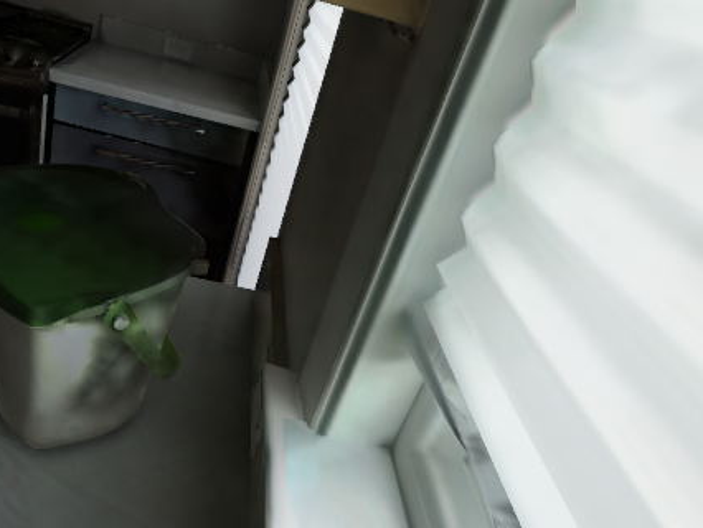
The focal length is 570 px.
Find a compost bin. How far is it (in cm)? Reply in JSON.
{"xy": [94, 274], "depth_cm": 52.1}
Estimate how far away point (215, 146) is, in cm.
200.2
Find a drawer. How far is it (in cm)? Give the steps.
Position in the image: (147, 121)
Opposite edges: (54, 100), (245, 148)
Apparent size = sqrt((245 - 54)^2 + (148 - 100)^2) = 197 px
Physical size: about 65.4 cm
Depth = focal length * physical size / apparent size = 570 * 65.4 / 197 = 189.2 cm
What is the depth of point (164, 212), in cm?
63.5
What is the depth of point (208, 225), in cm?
215.2
